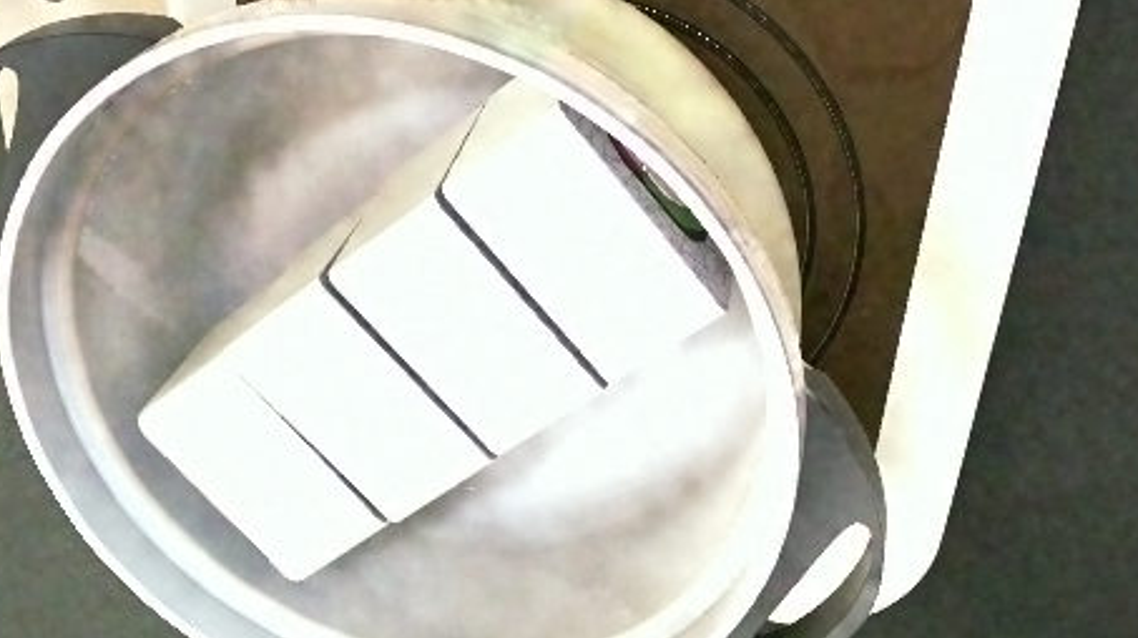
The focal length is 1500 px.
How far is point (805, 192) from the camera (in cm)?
23.9
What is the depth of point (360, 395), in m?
0.219
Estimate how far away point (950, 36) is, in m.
0.222
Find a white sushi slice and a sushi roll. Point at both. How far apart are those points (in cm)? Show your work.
White sushi slice: pixel (400, 448), depth ≈ 22.3 cm
Sushi roll: pixel (184, 428), depth ≈ 22.5 cm
Gap in the image plane ≈ 3.3 cm
Depth gap = 22.5 - 22.3 = 0.2 cm
Total distance = √(gap in the image plane² + depth gap²) = √(3.3² + 0.2²) = 3.3 cm
